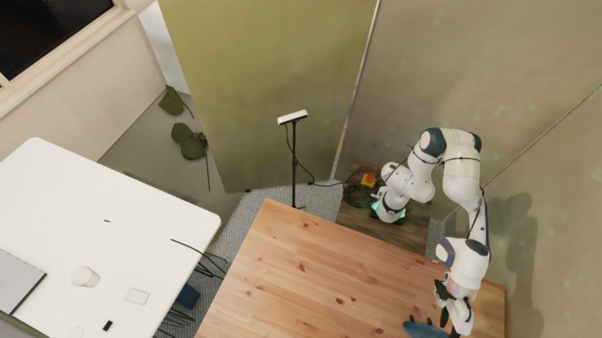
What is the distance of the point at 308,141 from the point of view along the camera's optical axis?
6.440 feet

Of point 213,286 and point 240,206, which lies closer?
point 213,286

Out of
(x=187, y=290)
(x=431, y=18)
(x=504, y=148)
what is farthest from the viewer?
(x=187, y=290)

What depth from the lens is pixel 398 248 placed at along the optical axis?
4.674ft

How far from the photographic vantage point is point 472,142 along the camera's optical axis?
1.080m

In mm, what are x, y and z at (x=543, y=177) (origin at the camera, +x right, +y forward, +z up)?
(1081, 1335, -38)

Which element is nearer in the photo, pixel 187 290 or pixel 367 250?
pixel 367 250

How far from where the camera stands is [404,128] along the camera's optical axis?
5.690ft

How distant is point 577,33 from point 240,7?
1.229 meters

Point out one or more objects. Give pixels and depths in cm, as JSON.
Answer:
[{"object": "cup", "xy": [92, 281], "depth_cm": 120.8}]

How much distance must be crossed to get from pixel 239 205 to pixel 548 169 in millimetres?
1879

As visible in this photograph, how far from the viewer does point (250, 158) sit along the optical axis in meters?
2.023

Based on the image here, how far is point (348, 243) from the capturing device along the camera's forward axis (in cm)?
142.6

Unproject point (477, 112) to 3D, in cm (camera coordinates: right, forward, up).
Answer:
(86.4, 146.4, 27.5)

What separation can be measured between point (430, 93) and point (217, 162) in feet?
4.411

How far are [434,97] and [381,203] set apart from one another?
0.601 metres

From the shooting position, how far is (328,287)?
1316 millimetres

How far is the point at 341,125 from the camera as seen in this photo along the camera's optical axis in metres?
1.880
